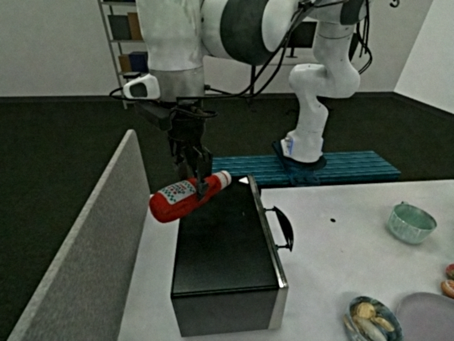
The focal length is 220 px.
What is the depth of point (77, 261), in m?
0.374
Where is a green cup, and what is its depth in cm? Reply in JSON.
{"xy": [408, 223], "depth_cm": 82.5}
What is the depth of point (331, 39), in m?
0.664
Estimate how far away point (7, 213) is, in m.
1.620
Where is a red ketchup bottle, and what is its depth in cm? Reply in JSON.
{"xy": [171, 202], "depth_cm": 43.4}
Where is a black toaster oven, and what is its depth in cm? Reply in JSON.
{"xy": [217, 273], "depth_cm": 44.2}
